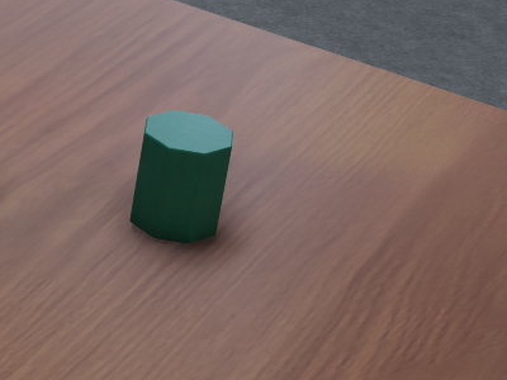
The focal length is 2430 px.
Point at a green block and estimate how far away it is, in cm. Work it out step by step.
Position in the image: (183, 209)
Edges: (171, 240), (192, 113)
Size in the image = sqrt((192 - 171)^2 + (240 - 113)^2) = 129 px
Real size ≈ 5.2 cm
Depth = focal length * real size / size in the image = 2430 * 5.2 / 129 = 98.0 cm
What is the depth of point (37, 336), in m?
0.891
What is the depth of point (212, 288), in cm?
93.9
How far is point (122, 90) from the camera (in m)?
1.089
